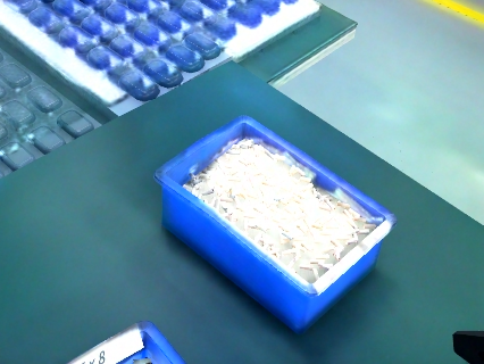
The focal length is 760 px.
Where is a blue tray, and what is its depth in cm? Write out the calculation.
Location: (195, 224)
Opposite edges: (188, 147), (357, 283)
Span in the image = sqrt((357 - 188)^2 + (283 - 147)^2) = 217 px
Actual span: about 17.4 cm
Depth = focal length * actual span / span in the image = 760 * 17.4 / 217 = 60.9 cm
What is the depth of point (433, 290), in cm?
61.0
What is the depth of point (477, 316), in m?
0.593
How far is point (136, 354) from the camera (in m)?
0.527
